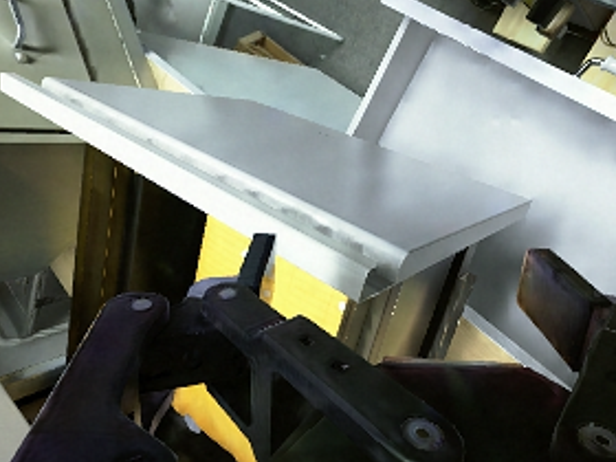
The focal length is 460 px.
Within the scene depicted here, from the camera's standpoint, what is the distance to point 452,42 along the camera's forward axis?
618 mm

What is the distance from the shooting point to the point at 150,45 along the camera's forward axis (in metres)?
0.950

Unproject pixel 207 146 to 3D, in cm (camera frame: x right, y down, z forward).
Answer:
(-6.9, -5.9, 31.4)

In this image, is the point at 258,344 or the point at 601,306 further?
the point at 601,306

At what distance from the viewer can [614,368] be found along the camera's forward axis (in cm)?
8.3

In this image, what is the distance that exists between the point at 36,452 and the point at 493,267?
25.22 inches

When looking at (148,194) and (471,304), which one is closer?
(148,194)

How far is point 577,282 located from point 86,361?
0.124 metres

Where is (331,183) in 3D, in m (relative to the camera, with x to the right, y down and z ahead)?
(0.015, -0.032, 0.300)

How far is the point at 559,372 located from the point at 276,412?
0.631 metres

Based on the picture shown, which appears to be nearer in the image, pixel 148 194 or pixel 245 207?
pixel 245 207

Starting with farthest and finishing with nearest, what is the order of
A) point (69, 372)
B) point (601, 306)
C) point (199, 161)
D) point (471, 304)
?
point (471, 304), point (199, 161), point (601, 306), point (69, 372)

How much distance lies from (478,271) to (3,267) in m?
1.016

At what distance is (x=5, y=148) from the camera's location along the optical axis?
597 millimetres

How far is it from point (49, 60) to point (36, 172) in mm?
167

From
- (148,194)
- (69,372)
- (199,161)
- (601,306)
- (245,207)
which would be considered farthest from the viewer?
(148,194)

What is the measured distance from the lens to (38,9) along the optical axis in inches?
26.79

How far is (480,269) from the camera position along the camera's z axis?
64.6cm

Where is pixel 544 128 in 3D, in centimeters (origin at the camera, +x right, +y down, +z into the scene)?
(30.1, -13.1, 56.6)

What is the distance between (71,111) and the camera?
1.051 feet

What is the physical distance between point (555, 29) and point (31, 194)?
807 millimetres

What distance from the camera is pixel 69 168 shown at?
72.0cm

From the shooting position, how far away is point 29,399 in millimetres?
530
